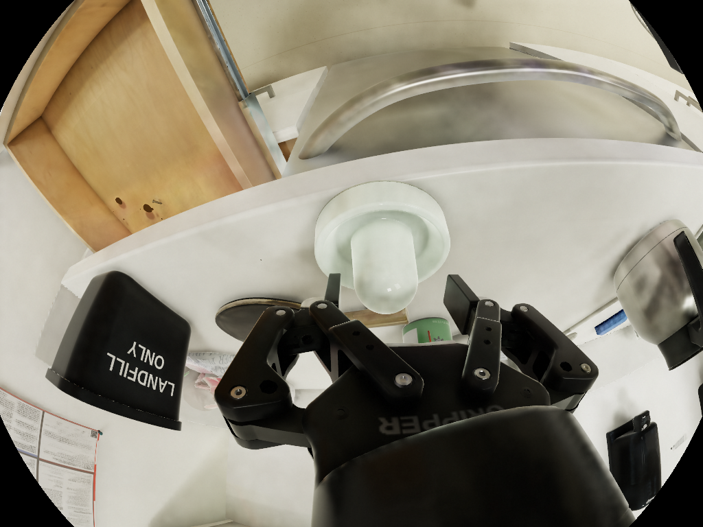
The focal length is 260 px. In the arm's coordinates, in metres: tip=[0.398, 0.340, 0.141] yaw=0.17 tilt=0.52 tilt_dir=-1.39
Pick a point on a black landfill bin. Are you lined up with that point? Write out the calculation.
Black landfill bin: at (128, 326)
Spot straight below the gripper: (387, 231)
Gap right in the picture: about -0.289 m
Gap up in the picture: about -0.086 m
Picture right, in the arm's axes = (cos(yaw), sin(yaw)) = (cos(0.17), sin(0.17)) = (0.986, 0.169)
Picture up, in the arm's axes = (-sin(yaw), cos(yaw)) = (-0.169, 0.986)
Move = gap right * picture right + gap up * picture up = -0.289 * (0.986, 0.169) + (-0.086) * (-0.169, 0.986) = (-0.270, -0.134) m
New position = tip + move = (0.398, 0.340) + (-0.270, -0.134) = (0.128, 0.206) m
Distance to move = sqrt((-0.270)^2 + (-0.134)^2) = 0.301 m
Lined up (within 0.02 m)? 0.301 >= 0.02, so no
